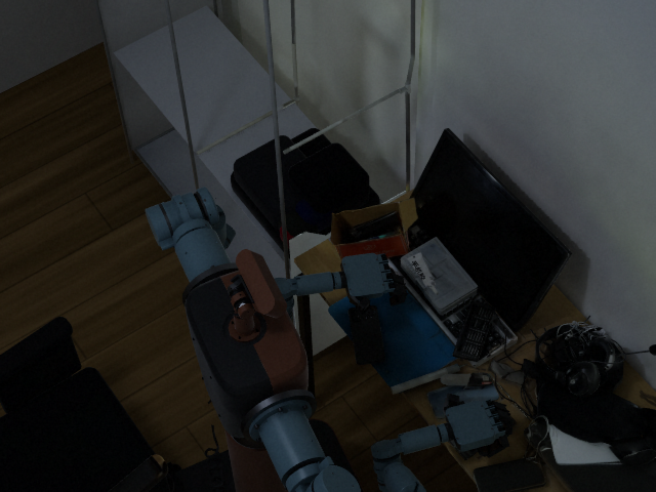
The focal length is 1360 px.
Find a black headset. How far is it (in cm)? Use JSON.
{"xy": [585, 377], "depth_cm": 321.3}
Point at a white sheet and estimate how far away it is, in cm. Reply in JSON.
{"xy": [578, 449], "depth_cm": 318.3}
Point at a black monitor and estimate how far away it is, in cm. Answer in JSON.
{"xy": [475, 199], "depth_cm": 341.5}
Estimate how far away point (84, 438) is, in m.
3.61
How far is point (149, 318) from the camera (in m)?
4.34
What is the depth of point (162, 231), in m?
3.06
